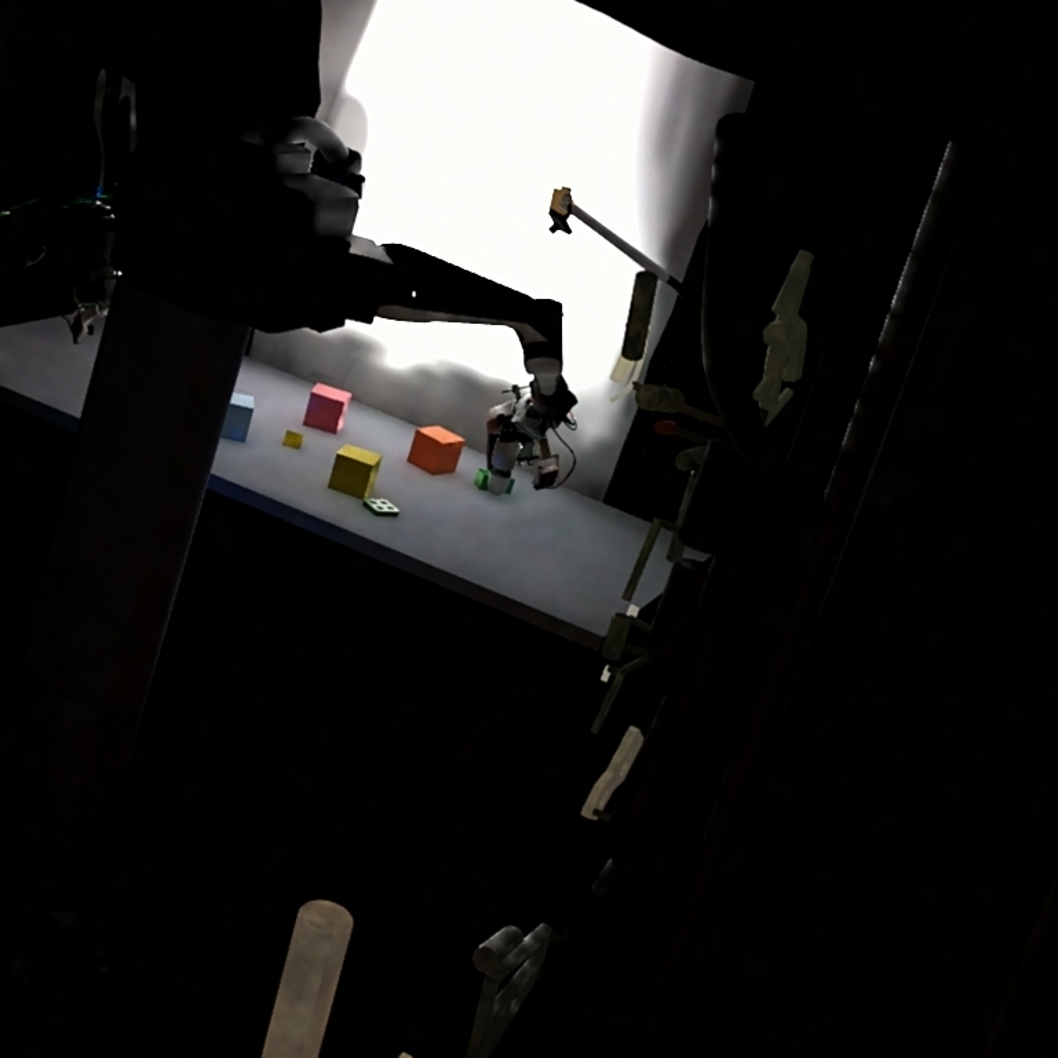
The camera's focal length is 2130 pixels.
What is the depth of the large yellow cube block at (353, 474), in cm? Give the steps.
True size ≈ 7.6 cm
Edges: (347, 494), (361, 449)
Size in pixels = √((361 − 347)² + (494 − 449)²) = 47 px
Distance from the camera = focal length × true size / size in pixels = 2130 × 7.6 / 47 = 344.4 cm
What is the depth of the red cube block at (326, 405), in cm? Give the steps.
True size ≈ 7.3 cm
Edges: (320, 429), (332, 388)
Size in pixels = √((332 − 320)² + (429 − 388)²) = 43 px
Distance from the camera = focal length × true size / size in pixels = 2130 × 7.3 / 43 = 361.6 cm
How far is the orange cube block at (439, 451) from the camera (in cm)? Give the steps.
True size ≈ 8.3 cm
Edges: (412, 443), (459, 458)
Size in pixels = √((459 − 412)² + (458 − 443)²) = 49 px
Distance from the camera = focal length × true size / size in pixels = 2130 × 8.3 / 49 = 360.8 cm
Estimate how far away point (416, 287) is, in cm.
291.4
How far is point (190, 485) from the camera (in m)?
2.827
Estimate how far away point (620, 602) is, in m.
3.177
